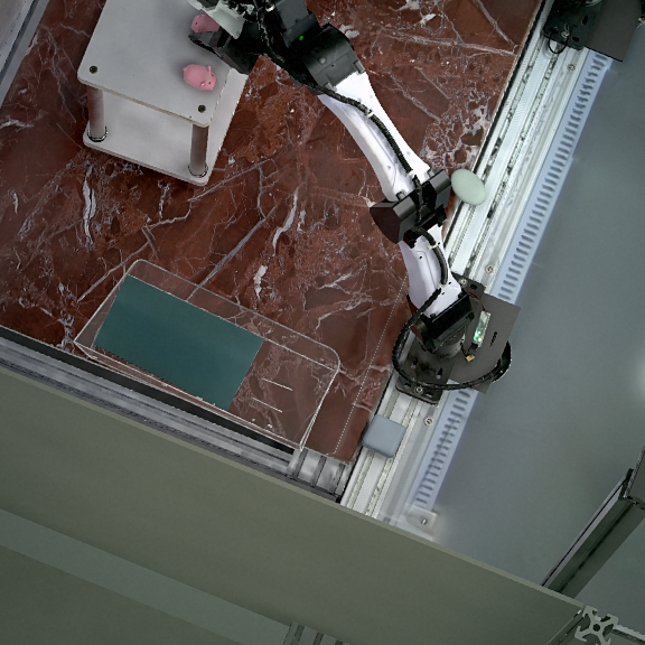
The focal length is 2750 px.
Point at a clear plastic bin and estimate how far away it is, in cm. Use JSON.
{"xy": [296, 366], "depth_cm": 376.2}
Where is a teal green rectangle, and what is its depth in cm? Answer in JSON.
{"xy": [153, 325], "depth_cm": 375.8}
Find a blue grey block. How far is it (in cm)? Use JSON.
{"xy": [388, 432], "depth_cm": 407.1}
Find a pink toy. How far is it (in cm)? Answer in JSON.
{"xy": [201, 81], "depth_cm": 383.0}
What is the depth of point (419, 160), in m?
3.717
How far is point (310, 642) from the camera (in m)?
4.013
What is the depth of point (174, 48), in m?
3.864
